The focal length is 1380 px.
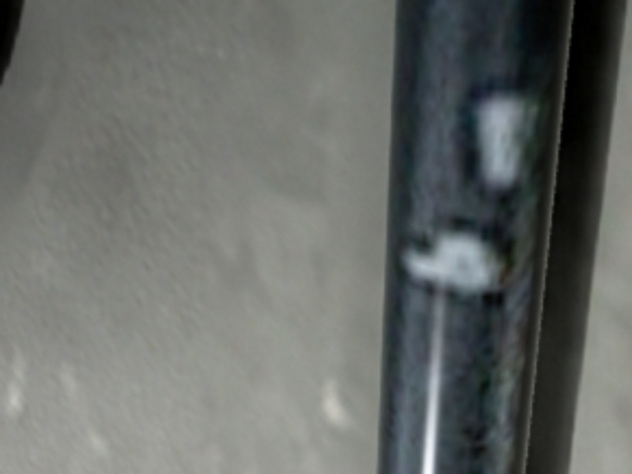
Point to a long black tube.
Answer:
(478, 314)

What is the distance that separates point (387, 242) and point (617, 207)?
0.031 m

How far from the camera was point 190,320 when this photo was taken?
9.73 inches

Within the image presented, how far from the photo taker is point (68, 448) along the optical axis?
0.288 m

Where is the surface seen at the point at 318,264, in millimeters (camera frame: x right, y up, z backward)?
(0, -4, -221)

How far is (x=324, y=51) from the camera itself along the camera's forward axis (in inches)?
8.07

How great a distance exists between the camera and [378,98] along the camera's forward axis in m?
0.201

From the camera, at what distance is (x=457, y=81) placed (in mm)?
158

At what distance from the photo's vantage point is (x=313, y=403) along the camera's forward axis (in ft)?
0.762

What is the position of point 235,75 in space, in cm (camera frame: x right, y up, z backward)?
(-1.2, 2.5, -21.9)

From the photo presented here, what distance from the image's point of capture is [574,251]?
0.186 metres

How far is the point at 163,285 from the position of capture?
24.9cm
